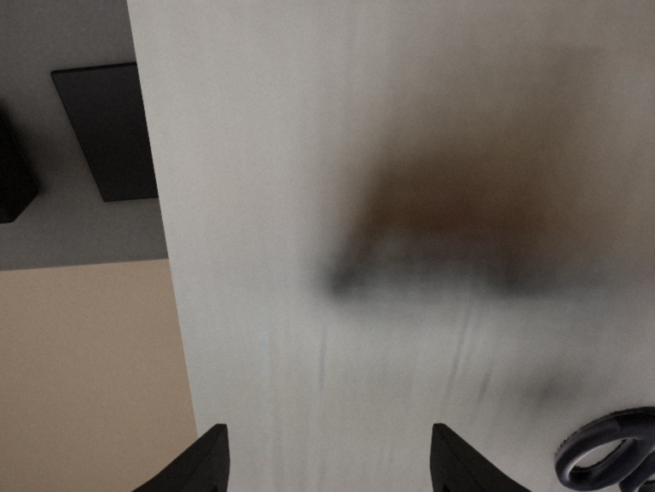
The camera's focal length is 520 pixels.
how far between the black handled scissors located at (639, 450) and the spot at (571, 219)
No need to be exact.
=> 0.12 meters
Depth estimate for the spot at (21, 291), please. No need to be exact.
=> 1.17 meters
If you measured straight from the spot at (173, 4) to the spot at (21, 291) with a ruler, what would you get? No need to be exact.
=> 1.25 meters
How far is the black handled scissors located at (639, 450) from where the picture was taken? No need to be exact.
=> 0.21 meters
